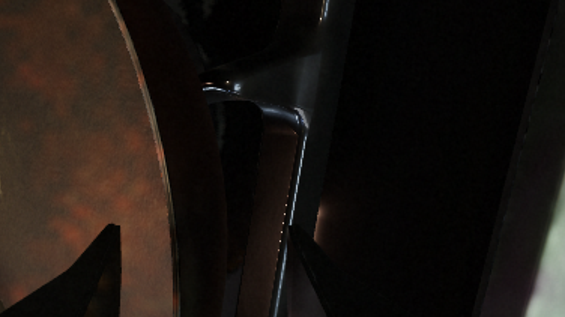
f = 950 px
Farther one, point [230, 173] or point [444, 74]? Point [230, 173]
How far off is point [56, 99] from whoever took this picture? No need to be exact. Roughly 29 centimeters
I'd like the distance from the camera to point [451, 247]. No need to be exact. Roughly 27 centimeters
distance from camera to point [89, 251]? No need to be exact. Roughly 18 centimeters
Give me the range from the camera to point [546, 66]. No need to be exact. Roughly 24 centimeters
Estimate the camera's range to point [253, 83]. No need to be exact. Roughly 24 centimeters
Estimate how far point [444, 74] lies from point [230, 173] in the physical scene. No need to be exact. Roughly 9 centimeters
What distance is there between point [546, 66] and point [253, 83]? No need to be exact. Roughly 7 centimeters
